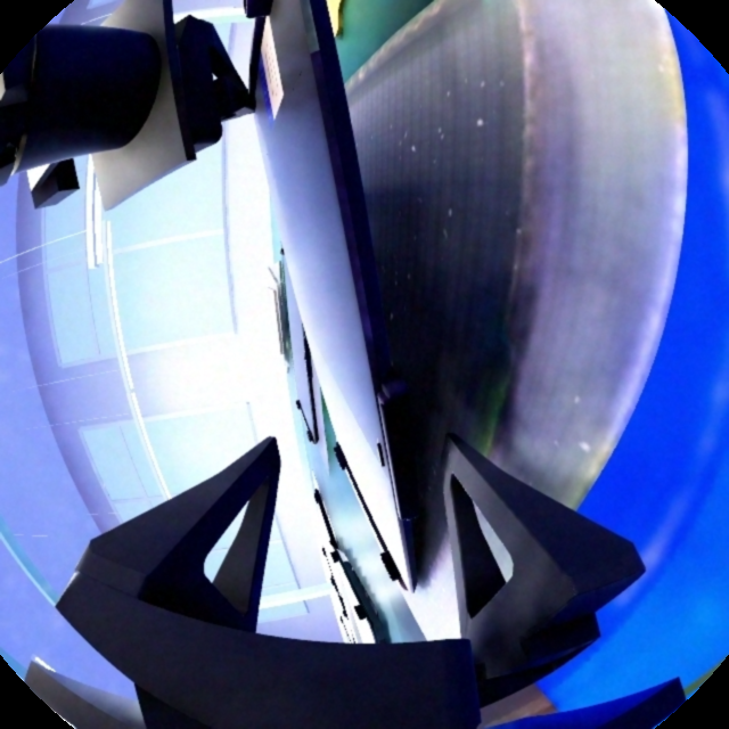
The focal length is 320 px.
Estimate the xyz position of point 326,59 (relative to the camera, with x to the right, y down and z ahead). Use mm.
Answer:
(-8, -64, 46)

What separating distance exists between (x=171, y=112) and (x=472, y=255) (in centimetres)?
12.7

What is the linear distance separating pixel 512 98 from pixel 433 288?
85 mm

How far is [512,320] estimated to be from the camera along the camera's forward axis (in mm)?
95

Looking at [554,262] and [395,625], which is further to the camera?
[395,625]

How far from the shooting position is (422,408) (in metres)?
0.16

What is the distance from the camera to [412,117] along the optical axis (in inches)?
4.64

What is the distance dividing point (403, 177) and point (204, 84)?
105mm

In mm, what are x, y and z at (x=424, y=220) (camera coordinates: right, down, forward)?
(27, -64, 131)

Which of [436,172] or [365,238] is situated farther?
[436,172]

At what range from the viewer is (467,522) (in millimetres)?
90

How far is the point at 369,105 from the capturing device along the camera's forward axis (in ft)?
0.51

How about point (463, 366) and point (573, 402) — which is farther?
point (463, 366)

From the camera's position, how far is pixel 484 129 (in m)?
0.08

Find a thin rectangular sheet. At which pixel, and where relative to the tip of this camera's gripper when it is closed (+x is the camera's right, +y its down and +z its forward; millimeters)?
(317, 390), offset (-70, 9, 371)

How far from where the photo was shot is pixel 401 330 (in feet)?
0.57

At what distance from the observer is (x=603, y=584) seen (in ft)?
0.10
